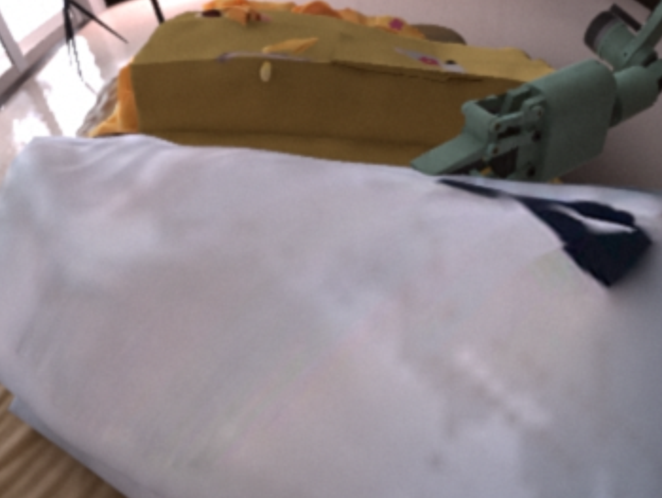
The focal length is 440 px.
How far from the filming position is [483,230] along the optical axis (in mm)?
238

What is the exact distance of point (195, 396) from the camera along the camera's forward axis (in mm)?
217

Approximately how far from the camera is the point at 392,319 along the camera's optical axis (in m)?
0.21

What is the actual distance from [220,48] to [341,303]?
0.58 meters

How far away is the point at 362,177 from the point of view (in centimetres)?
27.6

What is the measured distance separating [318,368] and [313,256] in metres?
0.06

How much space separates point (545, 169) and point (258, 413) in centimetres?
29.1

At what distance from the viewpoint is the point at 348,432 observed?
189mm

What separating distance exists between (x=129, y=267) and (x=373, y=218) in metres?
0.14

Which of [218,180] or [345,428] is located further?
[218,180]

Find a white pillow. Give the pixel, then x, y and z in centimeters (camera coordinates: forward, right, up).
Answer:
[210, 353], at (22.0, -6.2, -5.4)

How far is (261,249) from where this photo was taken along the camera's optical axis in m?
0.24

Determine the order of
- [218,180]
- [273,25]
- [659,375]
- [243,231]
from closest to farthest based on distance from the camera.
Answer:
[659,375] → [243,231] → [218,180] → [273,25]

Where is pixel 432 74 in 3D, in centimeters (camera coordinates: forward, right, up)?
(60.6, 15.2, 25.3)

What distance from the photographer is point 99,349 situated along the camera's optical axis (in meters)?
0.24

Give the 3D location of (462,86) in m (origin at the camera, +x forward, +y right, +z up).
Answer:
(0.612, 0.199, 0.240)

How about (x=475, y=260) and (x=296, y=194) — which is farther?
(x=296, y=194)

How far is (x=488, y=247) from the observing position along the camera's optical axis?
228 millimetres
